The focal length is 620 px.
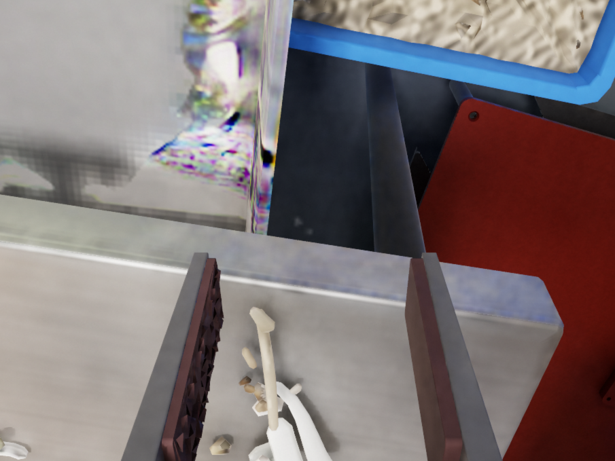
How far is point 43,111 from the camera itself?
448 mm

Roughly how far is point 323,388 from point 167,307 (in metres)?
0.088

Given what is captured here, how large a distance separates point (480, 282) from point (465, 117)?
44.4cm

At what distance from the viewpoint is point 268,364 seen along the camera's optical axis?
0.281 m

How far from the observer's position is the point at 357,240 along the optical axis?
1.108m

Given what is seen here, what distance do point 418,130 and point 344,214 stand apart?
0.195 metres

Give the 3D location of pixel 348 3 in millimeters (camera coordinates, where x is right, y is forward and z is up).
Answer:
(47, 705, 259)

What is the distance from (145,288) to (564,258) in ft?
2.126

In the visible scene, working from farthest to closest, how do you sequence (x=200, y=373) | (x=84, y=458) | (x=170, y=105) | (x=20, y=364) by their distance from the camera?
(x=170, y=105)
(x=84, y=458)
(x=20, y=364)
(x=200, y=373)

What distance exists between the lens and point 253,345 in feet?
0.989

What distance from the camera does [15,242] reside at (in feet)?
0.929

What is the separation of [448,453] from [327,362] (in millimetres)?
197

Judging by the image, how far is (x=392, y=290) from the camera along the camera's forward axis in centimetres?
28.9

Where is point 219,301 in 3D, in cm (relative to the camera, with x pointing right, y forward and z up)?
(-2.2, 15.2, -1.7)

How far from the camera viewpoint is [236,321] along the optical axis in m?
0.295

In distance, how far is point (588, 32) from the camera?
70.7 cm

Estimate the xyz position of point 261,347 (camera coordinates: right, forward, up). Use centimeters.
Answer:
(-2.1, 28.2, -5.4)

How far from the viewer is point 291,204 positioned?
108.2 centimetres

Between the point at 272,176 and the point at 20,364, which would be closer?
the point at 20,364

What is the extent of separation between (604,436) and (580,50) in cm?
59.2

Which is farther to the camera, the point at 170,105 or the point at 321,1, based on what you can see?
the point at 321,1

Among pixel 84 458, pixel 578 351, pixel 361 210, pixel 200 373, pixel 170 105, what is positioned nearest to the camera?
pixel 200 373

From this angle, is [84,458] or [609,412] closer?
[84,458]
